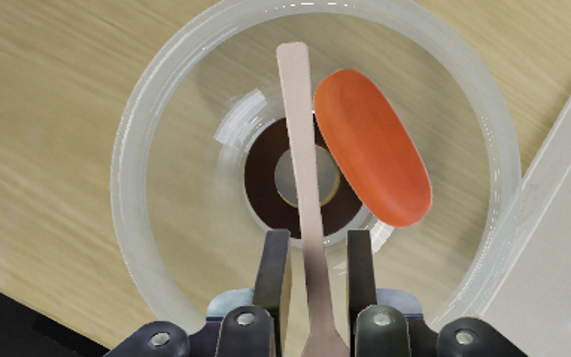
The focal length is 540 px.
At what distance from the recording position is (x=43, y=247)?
30.3 cm

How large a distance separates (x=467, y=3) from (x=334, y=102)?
11.4 cm

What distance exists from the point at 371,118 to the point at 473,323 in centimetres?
15.3

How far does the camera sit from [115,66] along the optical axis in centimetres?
30.0

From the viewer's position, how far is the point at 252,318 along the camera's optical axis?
127 millimetres

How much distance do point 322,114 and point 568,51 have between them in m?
0.163

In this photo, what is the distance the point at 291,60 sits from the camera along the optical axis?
198mm

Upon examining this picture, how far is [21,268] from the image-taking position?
303 mm

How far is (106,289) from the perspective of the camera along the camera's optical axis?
30.5 cm

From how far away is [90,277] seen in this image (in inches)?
11.98

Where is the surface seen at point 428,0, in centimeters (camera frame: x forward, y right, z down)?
(30.4, 8.2, -10.1)

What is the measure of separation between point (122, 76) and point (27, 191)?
0.080m

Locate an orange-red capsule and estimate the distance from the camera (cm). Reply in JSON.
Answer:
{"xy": [379, 163], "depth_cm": 25.9}

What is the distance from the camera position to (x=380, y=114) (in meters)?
0.264

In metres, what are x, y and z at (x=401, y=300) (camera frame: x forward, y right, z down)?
(0.137, 0.030, 0.032)
